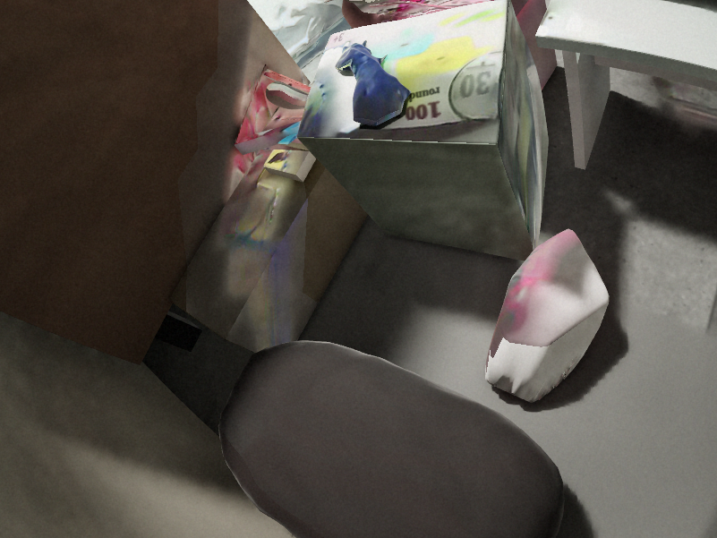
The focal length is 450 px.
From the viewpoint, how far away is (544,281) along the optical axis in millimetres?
491

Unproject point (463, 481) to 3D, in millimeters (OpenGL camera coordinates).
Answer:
(93, -190, -370)

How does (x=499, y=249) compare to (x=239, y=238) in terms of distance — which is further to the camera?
(x=239, y=238)

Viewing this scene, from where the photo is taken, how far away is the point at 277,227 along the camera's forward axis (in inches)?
25.76

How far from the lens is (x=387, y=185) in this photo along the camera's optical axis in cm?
56.4

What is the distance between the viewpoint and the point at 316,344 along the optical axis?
1.758 feet

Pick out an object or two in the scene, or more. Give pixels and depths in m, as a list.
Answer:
- pink white packet (540, 344): 0.476 m
- small yellow-topped box (281, 166): 0.670 m
- printed cardboard box (448, 175): 0.477 m

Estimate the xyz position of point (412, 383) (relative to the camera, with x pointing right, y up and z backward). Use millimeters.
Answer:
(55, -119, -459)

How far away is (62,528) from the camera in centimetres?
27.0

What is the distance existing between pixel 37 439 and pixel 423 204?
0.532 metres

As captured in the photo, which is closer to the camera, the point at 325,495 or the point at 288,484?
the point at 325,495

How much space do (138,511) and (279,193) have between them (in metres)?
0.483

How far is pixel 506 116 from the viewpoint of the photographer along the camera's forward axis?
409mm

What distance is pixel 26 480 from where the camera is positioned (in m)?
0.294

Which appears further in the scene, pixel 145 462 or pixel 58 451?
pixel 145 462

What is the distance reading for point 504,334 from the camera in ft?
1.641

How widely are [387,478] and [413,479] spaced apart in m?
0.025

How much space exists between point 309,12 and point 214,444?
97.9cm
